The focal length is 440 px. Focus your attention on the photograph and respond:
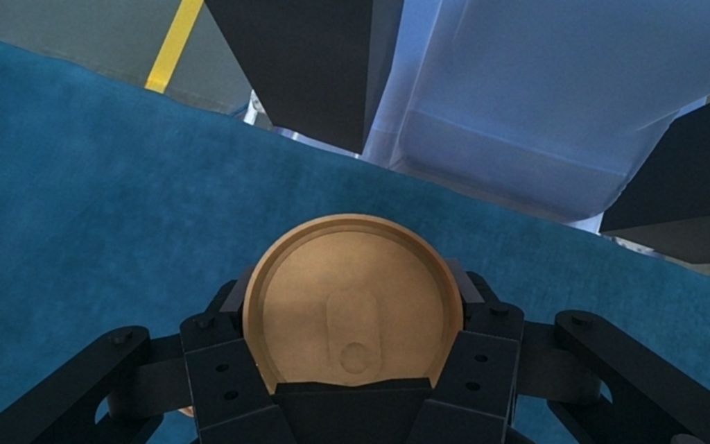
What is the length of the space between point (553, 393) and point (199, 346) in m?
0.085

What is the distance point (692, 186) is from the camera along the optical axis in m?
0.477

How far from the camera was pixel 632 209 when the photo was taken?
0.572m

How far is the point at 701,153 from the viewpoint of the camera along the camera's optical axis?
0.480 meters

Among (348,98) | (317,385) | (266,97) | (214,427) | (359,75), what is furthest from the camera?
(266,97)

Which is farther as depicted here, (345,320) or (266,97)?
(266,97)

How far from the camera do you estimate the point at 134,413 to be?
0.345ft

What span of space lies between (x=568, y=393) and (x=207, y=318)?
3.51 inches

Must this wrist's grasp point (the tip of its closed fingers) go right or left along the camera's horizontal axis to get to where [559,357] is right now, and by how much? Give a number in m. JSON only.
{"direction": "right", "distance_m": 0.049}

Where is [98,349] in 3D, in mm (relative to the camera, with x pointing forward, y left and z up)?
(101, 58, -29)

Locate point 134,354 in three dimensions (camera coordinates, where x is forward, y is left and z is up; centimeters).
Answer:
(10.1, 5.0, -3.0)

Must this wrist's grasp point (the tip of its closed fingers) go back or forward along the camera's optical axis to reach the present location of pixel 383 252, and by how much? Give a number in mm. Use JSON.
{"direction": "back", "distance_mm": 38}

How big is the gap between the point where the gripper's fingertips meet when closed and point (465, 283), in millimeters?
42

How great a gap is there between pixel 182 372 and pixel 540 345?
0.086 meters

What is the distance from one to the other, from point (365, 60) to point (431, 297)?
11.36 inches

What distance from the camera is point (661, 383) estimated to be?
83 millimetres

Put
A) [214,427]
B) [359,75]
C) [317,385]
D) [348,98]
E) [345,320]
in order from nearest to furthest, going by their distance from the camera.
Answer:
[214,427], [317,385], [345,320], [359,75], [348,98]

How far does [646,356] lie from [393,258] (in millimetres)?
59

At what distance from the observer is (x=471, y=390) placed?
0.255 feet

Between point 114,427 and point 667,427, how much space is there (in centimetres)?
11.5

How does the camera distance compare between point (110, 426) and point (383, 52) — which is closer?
point (110, 426)

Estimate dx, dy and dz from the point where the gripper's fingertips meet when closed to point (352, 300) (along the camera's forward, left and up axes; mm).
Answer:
(-40, 0, 3)

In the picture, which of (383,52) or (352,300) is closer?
(352,300)

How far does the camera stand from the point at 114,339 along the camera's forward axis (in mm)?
103

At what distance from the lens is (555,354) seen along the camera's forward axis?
0.104 meters

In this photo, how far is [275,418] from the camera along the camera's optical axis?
6.6cm

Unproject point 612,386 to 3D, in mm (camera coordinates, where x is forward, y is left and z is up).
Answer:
(88, -51, -33)
